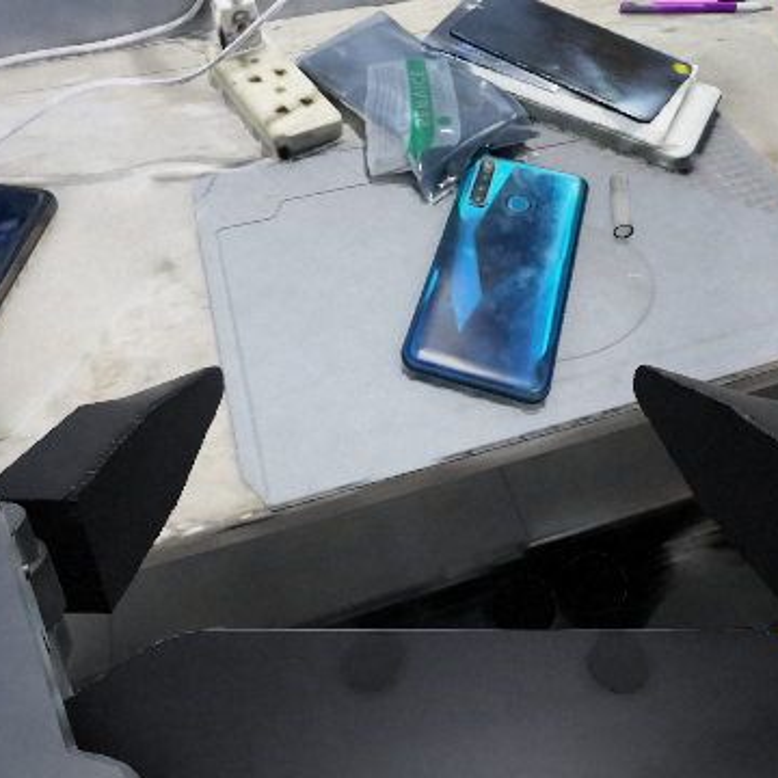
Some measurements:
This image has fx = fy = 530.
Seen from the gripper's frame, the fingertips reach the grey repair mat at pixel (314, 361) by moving 5cm to the left, 5cm down and 13cm forward.
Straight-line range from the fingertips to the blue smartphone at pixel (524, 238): 20cm.
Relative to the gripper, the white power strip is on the left.
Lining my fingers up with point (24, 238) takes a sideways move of 22cm to the left.
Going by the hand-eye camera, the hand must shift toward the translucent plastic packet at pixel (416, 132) up.
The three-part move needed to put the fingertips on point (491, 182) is 5cm to the right, 3cm up and 22cm forward.
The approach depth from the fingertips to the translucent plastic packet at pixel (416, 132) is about 23cm.
